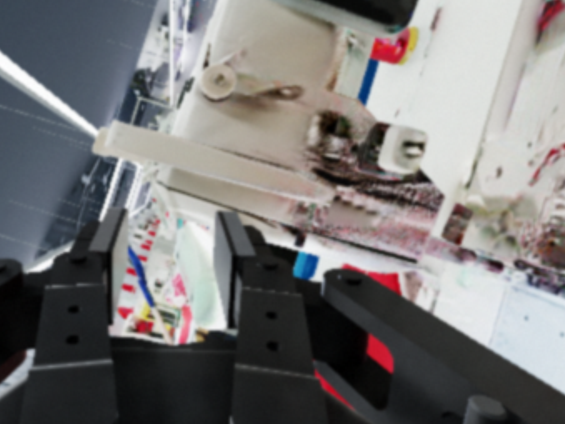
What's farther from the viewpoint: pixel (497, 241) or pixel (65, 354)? pixel (497, 241)
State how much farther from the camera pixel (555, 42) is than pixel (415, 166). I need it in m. 0.136
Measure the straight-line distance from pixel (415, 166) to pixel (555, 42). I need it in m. 0.202
